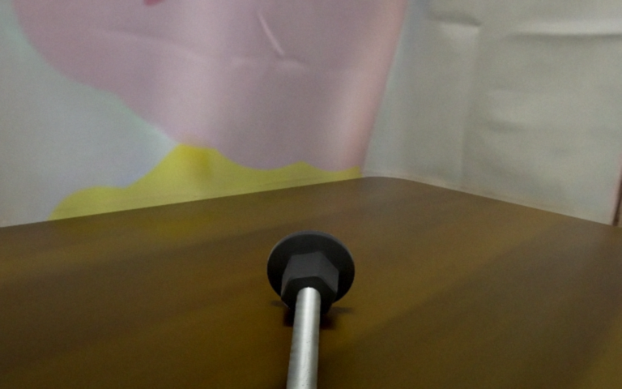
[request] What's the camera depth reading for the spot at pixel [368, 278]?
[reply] The spot at pixel [368, 278] sits about 0.270 metres away.
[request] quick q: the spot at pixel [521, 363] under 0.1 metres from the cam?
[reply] No.
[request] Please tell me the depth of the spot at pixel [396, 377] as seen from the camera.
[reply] 0.179 metres from the camera.
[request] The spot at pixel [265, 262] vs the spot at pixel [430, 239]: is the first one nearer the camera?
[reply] Yes.
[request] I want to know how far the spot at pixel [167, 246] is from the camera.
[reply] 0.287 metres or so.
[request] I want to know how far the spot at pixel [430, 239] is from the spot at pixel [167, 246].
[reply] 0.185 metres
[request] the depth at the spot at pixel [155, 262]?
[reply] The spot at pixel [155, 262] sits about 0.261 metres away.
